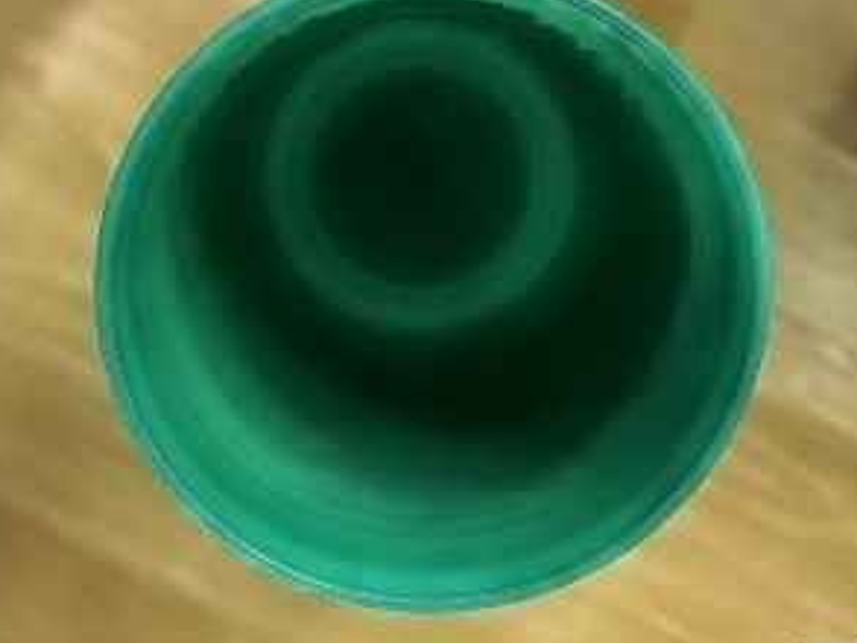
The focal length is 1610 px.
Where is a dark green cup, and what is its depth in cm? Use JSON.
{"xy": [434, 404], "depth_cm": 23.8}
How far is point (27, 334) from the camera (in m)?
0.265
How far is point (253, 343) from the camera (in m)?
0.228
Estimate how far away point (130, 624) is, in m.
0.280
